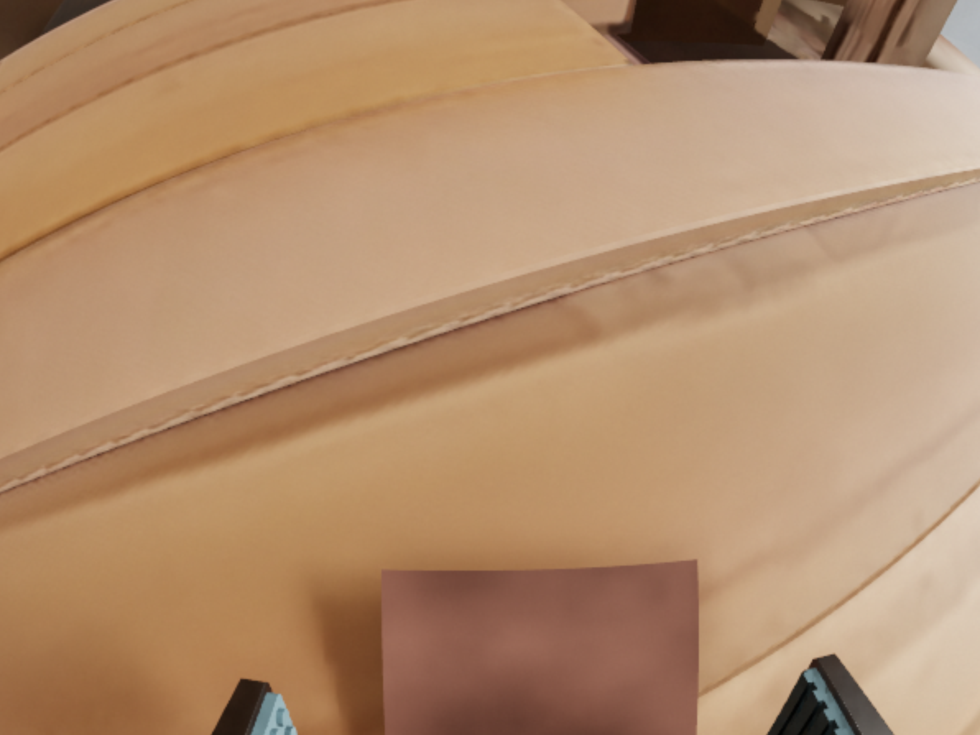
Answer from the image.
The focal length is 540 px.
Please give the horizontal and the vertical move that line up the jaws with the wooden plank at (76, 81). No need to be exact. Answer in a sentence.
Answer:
You'd go 10 inches to the left and 7 inches up.
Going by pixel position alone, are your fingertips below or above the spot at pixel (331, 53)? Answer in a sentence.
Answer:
The fingertips appear below the spot at pixel (331, 53) in the photo.
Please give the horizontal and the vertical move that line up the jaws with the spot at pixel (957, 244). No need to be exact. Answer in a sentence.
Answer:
You'd go 8 inches to the right and 3 inches up.
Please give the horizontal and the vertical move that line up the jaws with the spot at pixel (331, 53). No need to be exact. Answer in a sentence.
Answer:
You'd go 3 inches to the left and 6 inches up.
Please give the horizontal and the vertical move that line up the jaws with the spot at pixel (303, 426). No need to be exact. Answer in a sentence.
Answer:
You'd go 2 inches to the left and 1 inch up.
